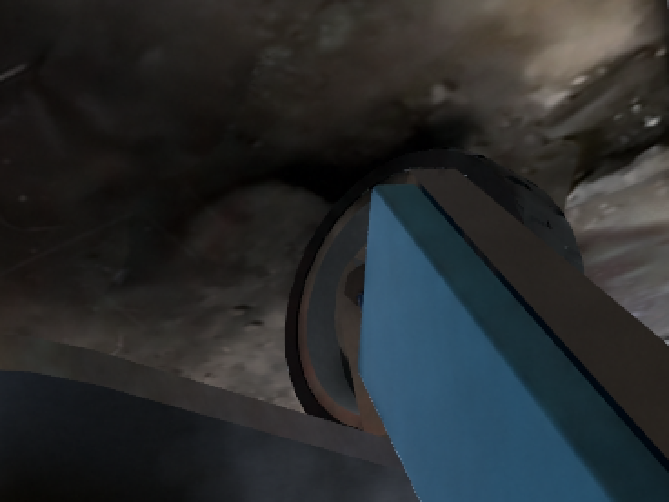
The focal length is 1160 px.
Looking through the camera, the spot at pixel (x=142, y=106) is about 576mm away.
The estimated depth of the spot at pixel (x=524, y=171) from the camera is 684mm.
Of the spot at pixel (x=208, y=286) and the spot at pixel (x=4, y=497), the more remote from the camera is the spot at pixel (x=208, y=286).
The image puts the spot at pixel (x=255, y=331) at a depth of 774mm.
Along the camera's viewing axis, the spot at pixel (x=329, y=433) is 338mm out.
From the look of it, the spot at pixel (x=633, y=346) is 61mm from the camera.
